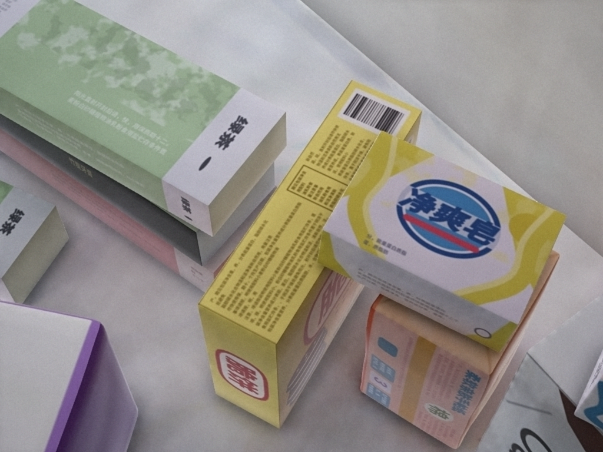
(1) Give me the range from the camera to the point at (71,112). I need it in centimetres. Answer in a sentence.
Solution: Measured from the camera, the point at (71,112) is 50.7 centimeters away.
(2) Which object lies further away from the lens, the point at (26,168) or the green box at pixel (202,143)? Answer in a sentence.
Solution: Measured from the camera, the farther of the point at (26,168) and the green box at pixel (202,143) is the point at (26,168).
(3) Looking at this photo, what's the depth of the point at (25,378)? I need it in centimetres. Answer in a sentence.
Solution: The distance between the lens and the point at (25,378) is 41.7 centimeters.
